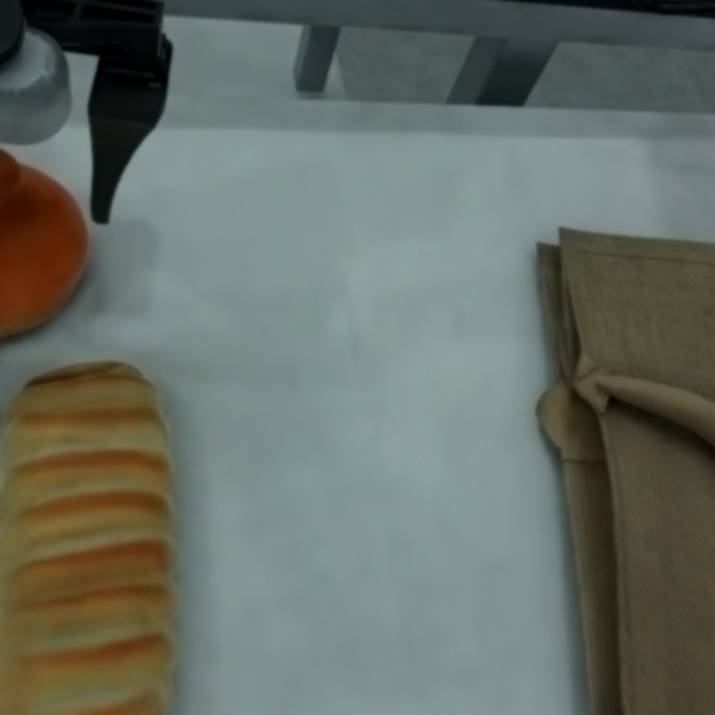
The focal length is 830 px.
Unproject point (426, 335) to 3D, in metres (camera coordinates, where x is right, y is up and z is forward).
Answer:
(0.037, 0.014, 0.430)

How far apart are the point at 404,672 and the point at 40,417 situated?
0.178m

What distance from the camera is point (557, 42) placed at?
1.688 feet

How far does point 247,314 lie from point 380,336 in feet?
0.222

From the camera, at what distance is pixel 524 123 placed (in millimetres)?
512

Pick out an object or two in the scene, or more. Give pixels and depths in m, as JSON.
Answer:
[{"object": "long striped bread", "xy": [42, 697], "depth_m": 0.299}]

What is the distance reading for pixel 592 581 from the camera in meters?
0.374

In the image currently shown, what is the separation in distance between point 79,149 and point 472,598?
0.294 meters

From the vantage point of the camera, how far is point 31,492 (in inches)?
12.75

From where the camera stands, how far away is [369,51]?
5.042 feet

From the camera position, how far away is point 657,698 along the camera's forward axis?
336 millimetres

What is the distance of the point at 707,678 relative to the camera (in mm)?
347

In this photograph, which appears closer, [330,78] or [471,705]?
[471,705]

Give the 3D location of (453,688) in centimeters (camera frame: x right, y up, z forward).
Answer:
(4.2, -13.3, 36.3)

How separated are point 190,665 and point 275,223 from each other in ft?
0.691

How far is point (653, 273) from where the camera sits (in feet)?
1.451
